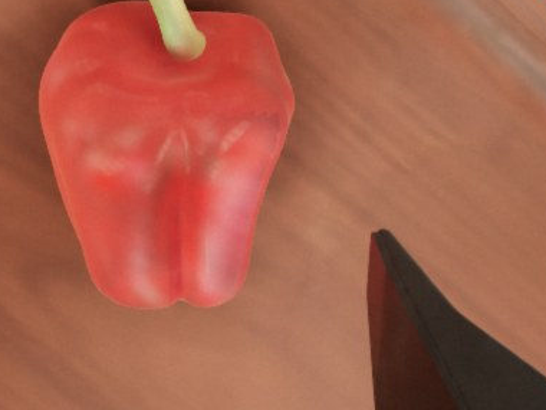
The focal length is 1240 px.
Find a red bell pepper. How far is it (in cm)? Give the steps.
Position in the image: (191, 163)
Opposite edges: (109, 297), (191, 11)
Span in the image = sqrt((191 - 109)^2 + (297 - 11)^2) = 298 px
Actual span: about 6.2 cm
Depth = focal length * actual span / span in the image = 1240 * 6.2 / 298 = 25.8 cm
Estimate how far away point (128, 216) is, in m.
0.241
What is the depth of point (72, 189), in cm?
24.4
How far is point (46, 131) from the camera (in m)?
0.248
